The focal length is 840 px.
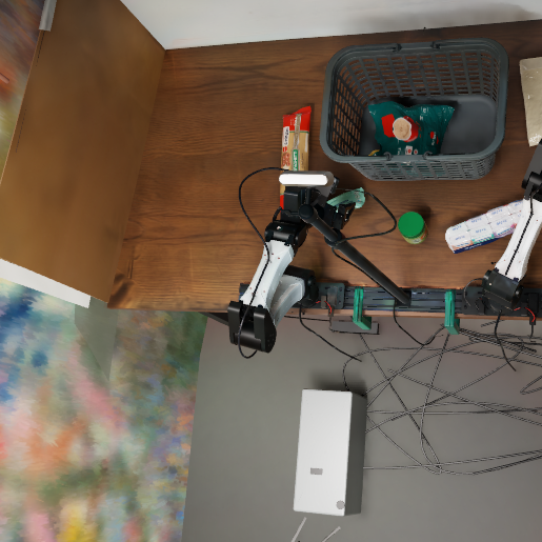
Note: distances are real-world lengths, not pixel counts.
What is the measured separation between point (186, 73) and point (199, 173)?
0.330 meters

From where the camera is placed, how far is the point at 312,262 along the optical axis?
229.7 centimetres

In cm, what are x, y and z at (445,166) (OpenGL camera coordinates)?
(42.6, 25.4, -206.5)

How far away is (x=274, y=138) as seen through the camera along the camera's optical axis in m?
2.421

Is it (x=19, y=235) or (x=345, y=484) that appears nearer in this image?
(x=19, y=235)

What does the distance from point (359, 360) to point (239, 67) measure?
1065 mm

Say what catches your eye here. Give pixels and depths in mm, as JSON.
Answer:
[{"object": "grey plastic basket", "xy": [467, 154], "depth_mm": 1937}]

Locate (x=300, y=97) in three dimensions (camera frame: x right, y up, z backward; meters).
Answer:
(0.084, 0.496, -2.425)

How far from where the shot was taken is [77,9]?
213.4cm

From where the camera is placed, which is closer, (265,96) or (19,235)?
(19,235)

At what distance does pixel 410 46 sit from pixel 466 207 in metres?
0.438

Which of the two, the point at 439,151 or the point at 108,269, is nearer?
the point at 439,151

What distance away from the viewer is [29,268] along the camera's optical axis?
2078 mm

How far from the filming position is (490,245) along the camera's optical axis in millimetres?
2152

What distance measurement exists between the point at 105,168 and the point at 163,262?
12.32 inches

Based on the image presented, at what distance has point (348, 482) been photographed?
2653 mm

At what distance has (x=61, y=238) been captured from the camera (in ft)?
7.191

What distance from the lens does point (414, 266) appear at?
2.203 meters
